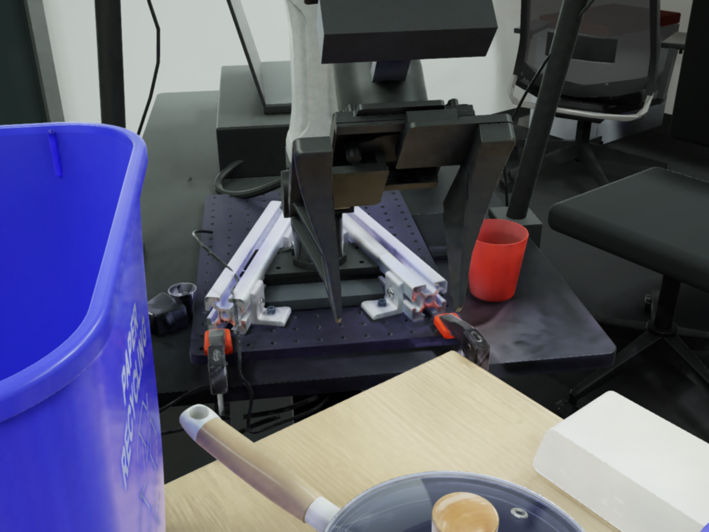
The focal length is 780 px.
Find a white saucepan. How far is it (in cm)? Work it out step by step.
Pixel: (251, 457)
Edges: (245, 482), (267, 452)
Apparent size = √((267 - 245)² + (482 - 452)²) = 37 px
Actual size ≈ 2.4 cm
Depth = focal length × actual size / apparent size = 780 × 2.4 / 37 = 50.6 cm
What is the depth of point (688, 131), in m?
2.00
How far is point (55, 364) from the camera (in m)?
0.24
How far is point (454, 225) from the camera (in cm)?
49.2
